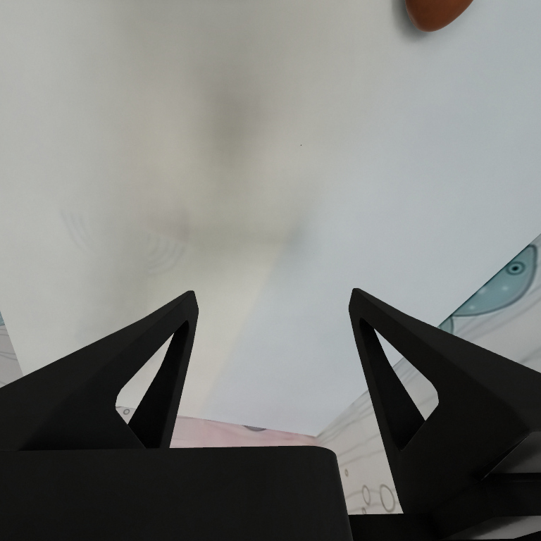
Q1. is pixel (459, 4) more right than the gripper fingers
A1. Yes.

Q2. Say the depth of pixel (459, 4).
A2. 131 mm.

